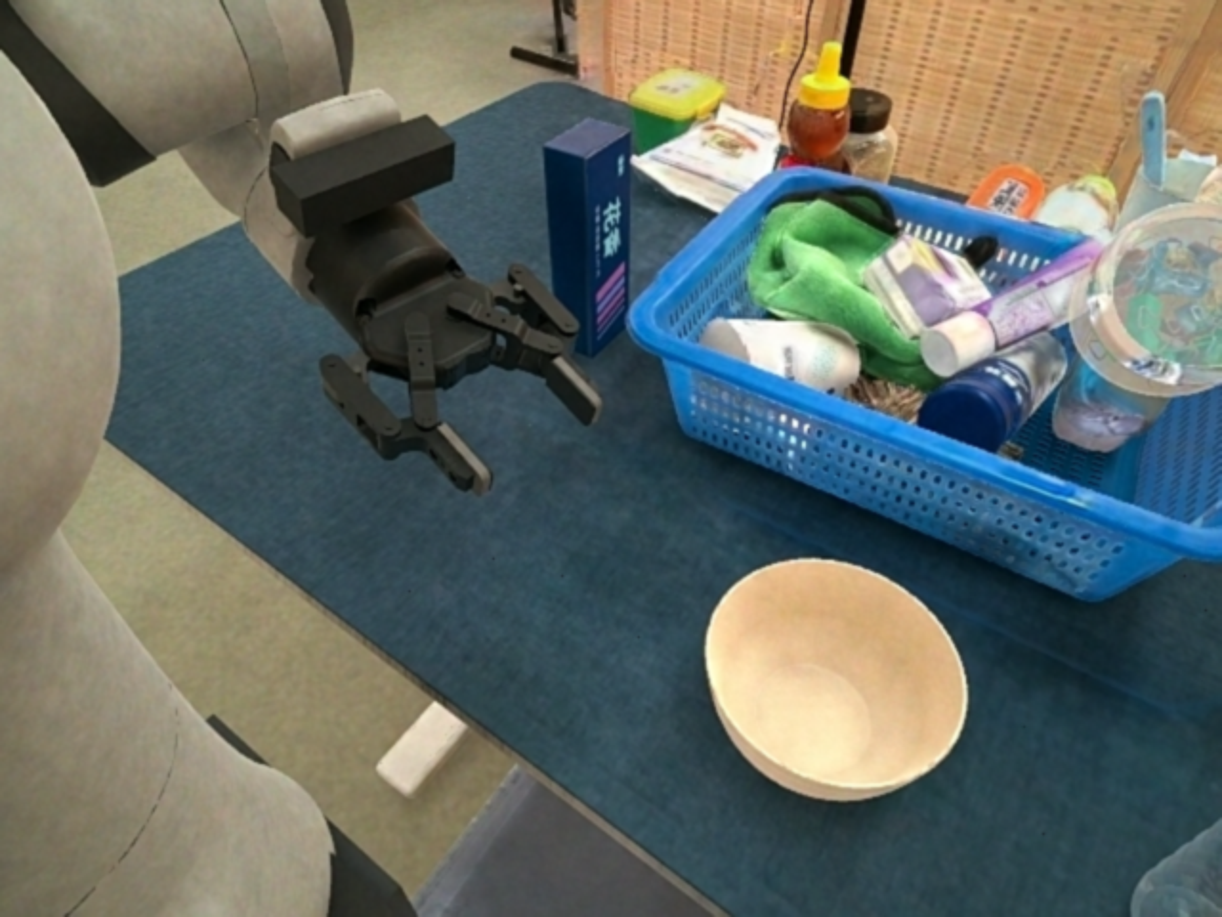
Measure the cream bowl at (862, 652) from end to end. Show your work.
Actual size ≈ 12.0 cm
Edges: (796, 559), (875, 796)
Apparent size = √((875 - 796)² + (796 - 559)²) = 250 px
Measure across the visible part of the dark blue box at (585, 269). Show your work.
Actual size ≈ 17.0 cm
Edges: (584, 355), (587, 118)
Apparent size = √((587 - 584)² + (355 - 118)²) = 237 px
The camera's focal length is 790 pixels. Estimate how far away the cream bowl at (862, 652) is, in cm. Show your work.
Depth = focal length · actual size / apparent size = 790 · 12.0 / 250 = 37.9 cm
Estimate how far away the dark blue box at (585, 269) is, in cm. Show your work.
Depth = focal length · actual size / apparent size = 790 · 17.0 / 237 = 56.7 cm
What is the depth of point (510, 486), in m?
0.524
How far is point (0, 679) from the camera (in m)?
0.168
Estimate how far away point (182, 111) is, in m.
0.381
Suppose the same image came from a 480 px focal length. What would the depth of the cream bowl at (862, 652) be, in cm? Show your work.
Depth = focal length · actual size / apparent size = 480 · 12.0 / 250 = 23.0 cm
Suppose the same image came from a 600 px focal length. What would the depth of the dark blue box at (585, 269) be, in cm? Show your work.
Depth = focal length · actual size / apparent size = 600 · 17.0 / 237 = 43.0 cm
